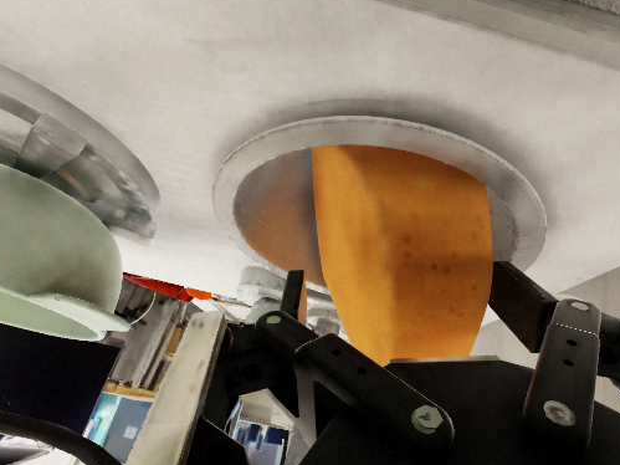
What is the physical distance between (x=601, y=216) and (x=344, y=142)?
0.114m

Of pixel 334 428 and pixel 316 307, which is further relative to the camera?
pixel 316 307

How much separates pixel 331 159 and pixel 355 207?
35 millimetres

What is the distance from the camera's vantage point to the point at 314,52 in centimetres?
11.1

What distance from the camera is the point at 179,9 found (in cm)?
11.0

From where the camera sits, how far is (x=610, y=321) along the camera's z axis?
109mm

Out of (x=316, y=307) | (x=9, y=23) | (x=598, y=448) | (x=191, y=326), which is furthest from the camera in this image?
(x=316, y=307)

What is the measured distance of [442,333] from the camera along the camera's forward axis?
13.7cm

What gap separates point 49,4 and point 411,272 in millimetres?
148

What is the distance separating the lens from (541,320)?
117 millimetres

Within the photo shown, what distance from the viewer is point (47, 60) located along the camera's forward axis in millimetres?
141

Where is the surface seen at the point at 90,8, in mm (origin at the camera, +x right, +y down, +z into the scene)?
(-68, -70, 117)

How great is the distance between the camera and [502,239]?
0.587 feet

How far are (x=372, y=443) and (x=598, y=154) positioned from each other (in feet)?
0.397

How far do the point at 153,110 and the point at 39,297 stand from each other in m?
0.084

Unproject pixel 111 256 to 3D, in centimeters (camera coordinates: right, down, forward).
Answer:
(-9.5, 1.2, 17.7)

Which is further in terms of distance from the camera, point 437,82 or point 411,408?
point 437,82

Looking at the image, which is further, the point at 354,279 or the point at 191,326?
the point at 354,279

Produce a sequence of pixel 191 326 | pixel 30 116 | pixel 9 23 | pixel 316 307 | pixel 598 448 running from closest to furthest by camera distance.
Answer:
pixel 598 448 → pixel 191 326 → pixel 9 23 → pixel 30 116 → pixel 316 307

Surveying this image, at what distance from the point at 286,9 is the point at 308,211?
156mm

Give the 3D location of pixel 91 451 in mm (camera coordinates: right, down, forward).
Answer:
(-66, 67, 110)

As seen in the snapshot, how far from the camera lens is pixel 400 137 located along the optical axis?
12.1cm

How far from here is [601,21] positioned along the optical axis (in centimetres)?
10.9
